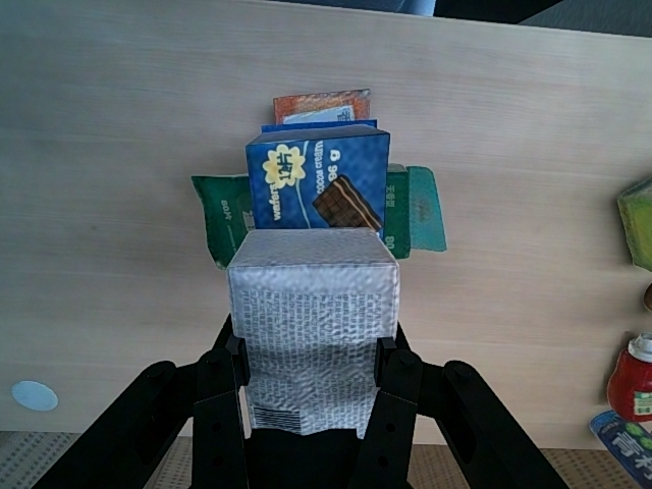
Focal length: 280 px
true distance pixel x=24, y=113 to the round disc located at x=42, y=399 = 0.501 m.
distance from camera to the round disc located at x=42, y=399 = 0.509 m.
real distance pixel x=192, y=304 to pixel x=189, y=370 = 0.366 m.
